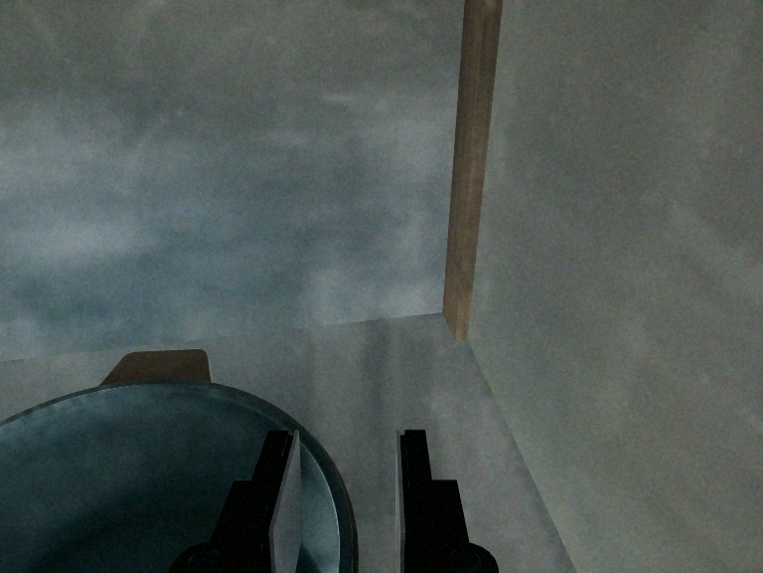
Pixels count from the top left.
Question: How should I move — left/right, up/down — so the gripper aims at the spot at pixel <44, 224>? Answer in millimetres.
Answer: Move the gripper 132mm left and 45mm up.

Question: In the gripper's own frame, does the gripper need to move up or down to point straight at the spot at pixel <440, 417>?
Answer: Shift down.

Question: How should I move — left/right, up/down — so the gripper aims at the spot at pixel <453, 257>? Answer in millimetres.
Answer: Move the gripper 43mm right and 24mm up.

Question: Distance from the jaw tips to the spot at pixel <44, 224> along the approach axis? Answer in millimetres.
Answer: Something like 113mm.

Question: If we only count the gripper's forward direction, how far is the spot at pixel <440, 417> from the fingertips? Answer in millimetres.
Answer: 94mm.

